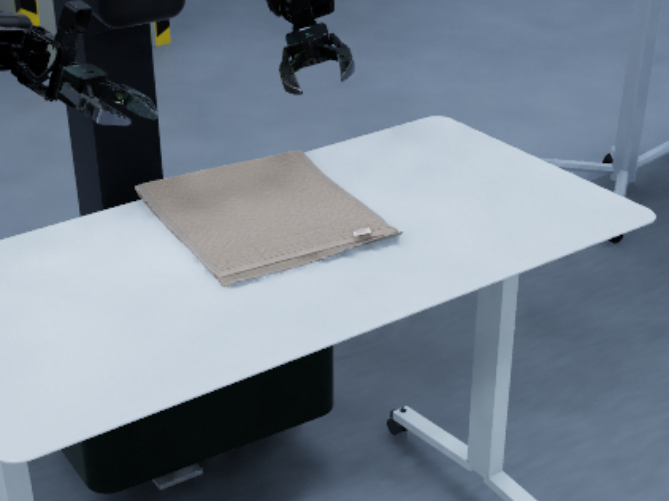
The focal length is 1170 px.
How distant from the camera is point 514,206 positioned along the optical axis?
2073 millimetres

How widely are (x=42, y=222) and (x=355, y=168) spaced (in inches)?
71.40

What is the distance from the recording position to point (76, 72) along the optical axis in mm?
1963

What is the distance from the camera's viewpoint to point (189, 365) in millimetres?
1633

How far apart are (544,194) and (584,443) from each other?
0.880 metres

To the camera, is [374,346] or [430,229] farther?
[374,346]

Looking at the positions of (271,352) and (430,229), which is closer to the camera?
(271,352)

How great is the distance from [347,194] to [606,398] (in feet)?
3.759

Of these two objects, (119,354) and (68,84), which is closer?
(119,354)

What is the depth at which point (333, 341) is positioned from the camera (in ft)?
5.532

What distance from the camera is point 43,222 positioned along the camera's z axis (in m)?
3.744

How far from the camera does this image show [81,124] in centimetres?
251.2

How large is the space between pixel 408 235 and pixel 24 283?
639mm

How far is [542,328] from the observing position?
320.7 cm

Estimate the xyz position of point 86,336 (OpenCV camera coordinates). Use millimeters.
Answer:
(-366, 127, 1701)

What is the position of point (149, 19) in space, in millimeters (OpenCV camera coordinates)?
(-353, -441, 2234)

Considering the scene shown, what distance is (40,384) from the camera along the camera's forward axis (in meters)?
1.592
